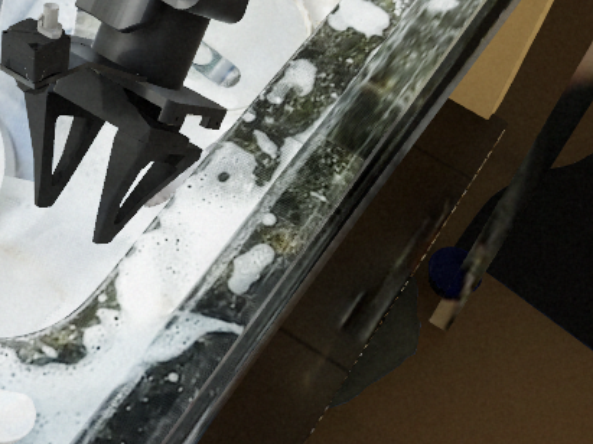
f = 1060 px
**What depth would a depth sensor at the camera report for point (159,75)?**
23.4 inches

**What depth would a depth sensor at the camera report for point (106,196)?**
23.8 inches

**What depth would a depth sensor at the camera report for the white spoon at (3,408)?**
24.5 inches

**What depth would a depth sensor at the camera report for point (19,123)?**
33.4 inches

